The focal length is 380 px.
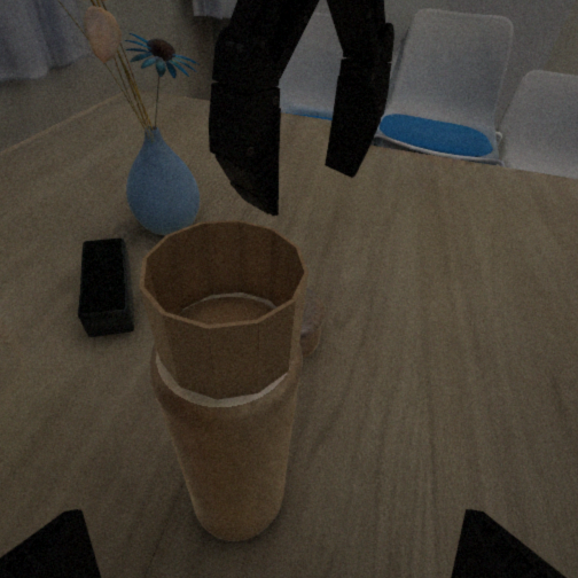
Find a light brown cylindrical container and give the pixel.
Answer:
[229, 383]

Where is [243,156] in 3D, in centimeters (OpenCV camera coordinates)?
(-2.3, -6.8, 19.3)

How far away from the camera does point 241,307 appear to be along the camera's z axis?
17.4 cm

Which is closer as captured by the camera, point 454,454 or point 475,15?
point 454,454

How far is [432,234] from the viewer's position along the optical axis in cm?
53.0

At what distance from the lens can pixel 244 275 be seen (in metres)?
0.172

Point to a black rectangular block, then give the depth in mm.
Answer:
(99, 286), 369 mm

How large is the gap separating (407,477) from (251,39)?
0.993ft

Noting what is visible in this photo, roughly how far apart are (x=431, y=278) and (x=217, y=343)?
398mm

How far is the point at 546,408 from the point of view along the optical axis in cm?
33.6

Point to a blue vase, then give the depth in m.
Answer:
(151, 200), 0.429 m

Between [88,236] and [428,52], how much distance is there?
1440 millimetres

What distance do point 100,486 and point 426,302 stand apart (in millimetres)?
354

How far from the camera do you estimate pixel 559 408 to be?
1.106 ft

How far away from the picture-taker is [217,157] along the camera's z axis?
8.29 inches

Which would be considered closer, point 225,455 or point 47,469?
point 225,455

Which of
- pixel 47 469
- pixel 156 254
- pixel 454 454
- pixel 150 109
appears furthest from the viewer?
pixel 150 109

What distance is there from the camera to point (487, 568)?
0.282ft

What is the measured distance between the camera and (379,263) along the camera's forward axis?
0.475 meters

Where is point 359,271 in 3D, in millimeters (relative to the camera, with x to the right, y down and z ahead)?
(88, -22, 461)
